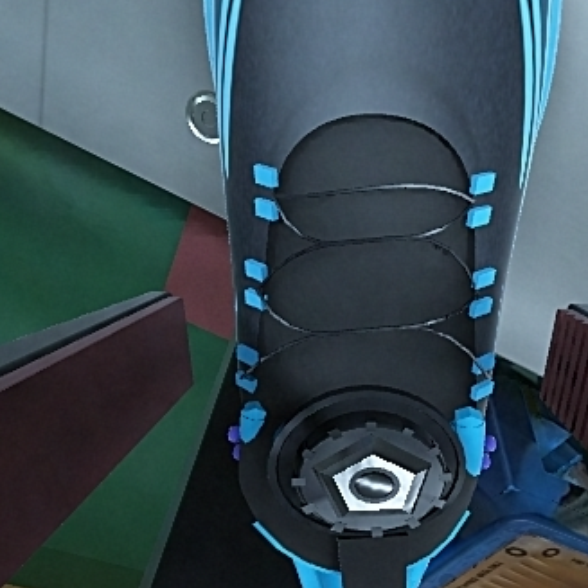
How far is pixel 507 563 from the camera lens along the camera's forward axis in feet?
1.95

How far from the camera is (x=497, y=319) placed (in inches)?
5.11

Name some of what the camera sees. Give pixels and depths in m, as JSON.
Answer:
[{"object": "brown rectangular panel", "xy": [578, 585], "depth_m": 0.603}]

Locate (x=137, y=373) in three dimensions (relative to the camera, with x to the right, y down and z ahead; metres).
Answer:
(-0.027, 0.017, 0.089)

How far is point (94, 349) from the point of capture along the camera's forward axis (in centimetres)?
7.6

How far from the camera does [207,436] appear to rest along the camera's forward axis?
506 millimetres

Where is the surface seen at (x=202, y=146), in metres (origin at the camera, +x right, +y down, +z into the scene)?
(-0.030, -0.044, 0.198)

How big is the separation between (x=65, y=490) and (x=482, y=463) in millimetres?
112

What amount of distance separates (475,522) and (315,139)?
681mm

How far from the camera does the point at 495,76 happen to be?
120mm

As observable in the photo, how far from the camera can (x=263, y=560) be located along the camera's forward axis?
15.73 inches

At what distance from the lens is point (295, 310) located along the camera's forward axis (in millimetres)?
128

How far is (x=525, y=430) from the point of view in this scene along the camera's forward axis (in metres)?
0.71
